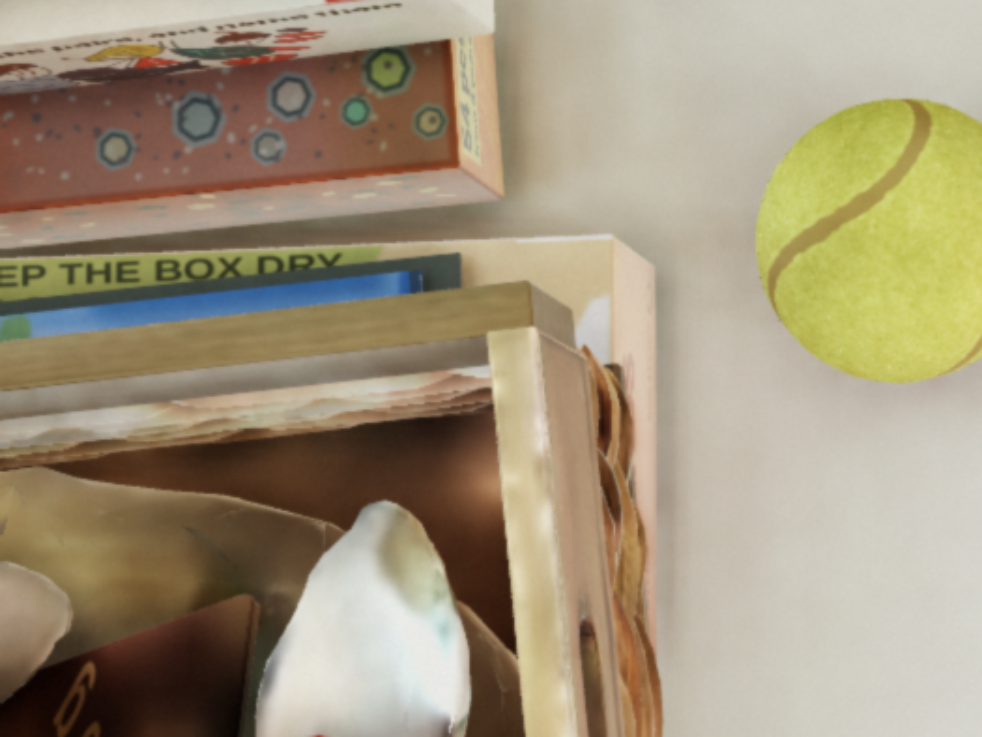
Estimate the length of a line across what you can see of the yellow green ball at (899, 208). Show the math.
Actual size: about 6.2 cm
Opposite edges: (899, 99), (899, 382)
Size in the image = 382 - 99 = 283 px
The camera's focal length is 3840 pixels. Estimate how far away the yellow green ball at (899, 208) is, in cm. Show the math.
Distance from the camera = focal length * actual size / size in the image = 3840 * 6.2 / 283 = 84.1 cm
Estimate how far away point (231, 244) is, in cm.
93.1
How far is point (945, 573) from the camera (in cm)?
90.1
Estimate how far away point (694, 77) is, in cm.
91.7
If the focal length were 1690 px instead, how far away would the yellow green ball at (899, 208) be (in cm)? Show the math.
Distance from the camera = focal length * actual size / size in the image = 1690 * 6.2 / 283 = 37.0 cm
